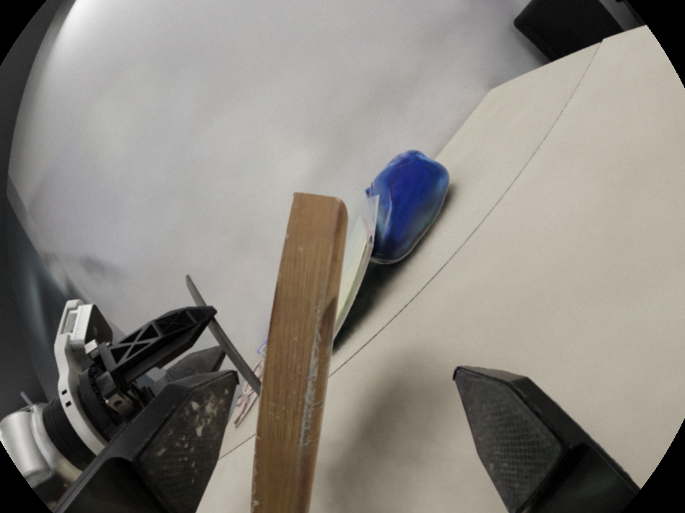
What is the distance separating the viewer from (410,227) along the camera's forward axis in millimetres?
343

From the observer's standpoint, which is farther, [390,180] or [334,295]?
[390,180]

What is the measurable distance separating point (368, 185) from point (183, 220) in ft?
1.835

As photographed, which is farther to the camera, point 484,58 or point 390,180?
point 484,58

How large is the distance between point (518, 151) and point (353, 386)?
0.345 metres

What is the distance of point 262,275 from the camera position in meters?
0.751

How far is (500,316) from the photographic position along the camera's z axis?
16.3cm

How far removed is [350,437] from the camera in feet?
0.683

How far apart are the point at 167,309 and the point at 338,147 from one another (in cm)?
82.4

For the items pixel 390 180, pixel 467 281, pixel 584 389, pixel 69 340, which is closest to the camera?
pixel 584 389

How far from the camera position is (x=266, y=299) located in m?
0.778

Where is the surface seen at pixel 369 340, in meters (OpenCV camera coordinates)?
(0.034, 0.104, 0.318)

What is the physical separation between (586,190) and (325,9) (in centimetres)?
73.6

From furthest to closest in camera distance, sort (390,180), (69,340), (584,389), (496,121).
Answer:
(496,121) → (390,180) → (69,340) → (584,389)

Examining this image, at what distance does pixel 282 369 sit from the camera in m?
0.101

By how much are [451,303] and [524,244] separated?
84mm

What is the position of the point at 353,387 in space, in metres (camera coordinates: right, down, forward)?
(0.013, 0.146, 0.271)

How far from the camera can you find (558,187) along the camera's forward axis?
17.0 centimetres

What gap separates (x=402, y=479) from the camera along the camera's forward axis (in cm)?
13.0

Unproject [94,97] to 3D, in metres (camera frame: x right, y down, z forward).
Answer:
(-0.942, -0.604, 0.556)

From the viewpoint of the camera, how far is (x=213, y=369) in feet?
0.542

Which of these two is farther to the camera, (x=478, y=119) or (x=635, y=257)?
(x=478, y=119)

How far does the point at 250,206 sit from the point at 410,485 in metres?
0.695
